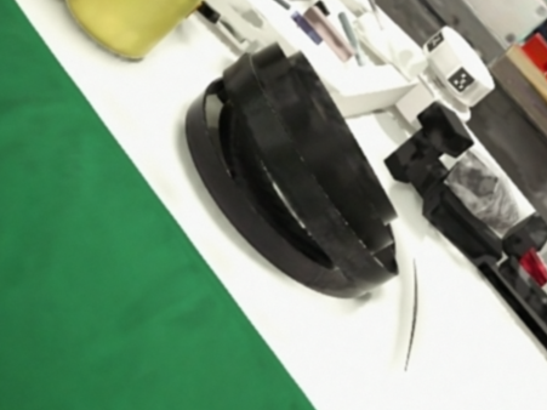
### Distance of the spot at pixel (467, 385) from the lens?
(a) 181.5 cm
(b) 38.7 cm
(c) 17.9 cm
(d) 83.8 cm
(d)

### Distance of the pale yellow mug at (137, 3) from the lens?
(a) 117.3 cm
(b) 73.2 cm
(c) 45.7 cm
(b)

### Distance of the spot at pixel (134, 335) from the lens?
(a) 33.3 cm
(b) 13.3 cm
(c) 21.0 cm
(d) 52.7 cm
(d)

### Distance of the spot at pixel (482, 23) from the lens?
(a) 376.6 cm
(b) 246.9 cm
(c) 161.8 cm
(c)

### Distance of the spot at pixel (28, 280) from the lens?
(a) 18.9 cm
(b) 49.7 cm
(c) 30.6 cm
(b)

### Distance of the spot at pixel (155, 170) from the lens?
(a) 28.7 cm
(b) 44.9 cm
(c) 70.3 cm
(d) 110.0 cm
(c)

